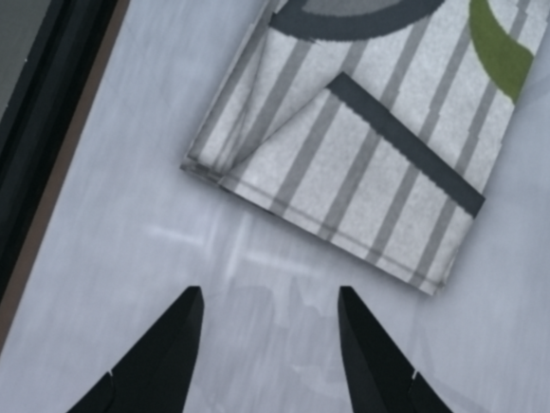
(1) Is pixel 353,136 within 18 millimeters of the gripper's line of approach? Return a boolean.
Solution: False
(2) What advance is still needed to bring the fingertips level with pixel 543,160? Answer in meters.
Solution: 0.112
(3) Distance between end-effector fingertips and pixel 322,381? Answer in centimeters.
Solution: 9.2
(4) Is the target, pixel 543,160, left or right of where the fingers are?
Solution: right
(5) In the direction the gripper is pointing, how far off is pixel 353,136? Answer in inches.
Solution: 3.6
